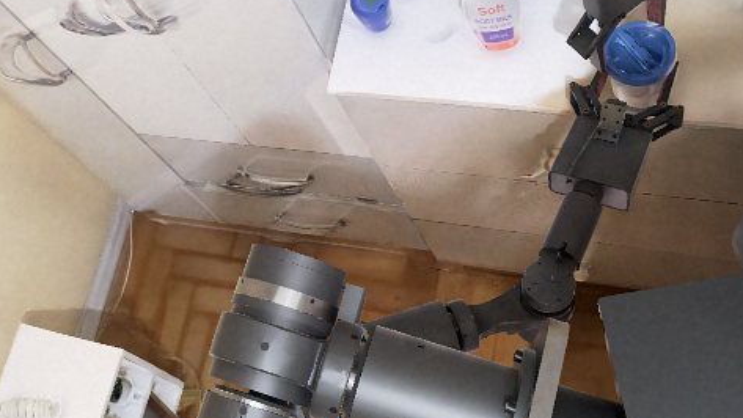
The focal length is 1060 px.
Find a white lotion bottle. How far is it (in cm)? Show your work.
Pixel: (503, 8)
Edge pixels: (463, 11), (521, 11)
Apparent span = 521 - 463 = 58 px
Actual span ≈ 7.6 cm
Distance from the camera = focal length · actual span / apparent span = 1060 · 7.6 / 58 = 138.9 cm
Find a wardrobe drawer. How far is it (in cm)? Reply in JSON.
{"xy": [391, 216], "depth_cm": 213.9}
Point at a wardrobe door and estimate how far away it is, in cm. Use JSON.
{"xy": [118, 57], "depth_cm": 176.1}
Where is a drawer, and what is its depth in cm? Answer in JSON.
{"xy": [508, 131], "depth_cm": 153.9}
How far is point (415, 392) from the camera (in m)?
0.812
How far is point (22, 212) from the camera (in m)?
2.327
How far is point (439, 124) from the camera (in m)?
1.582
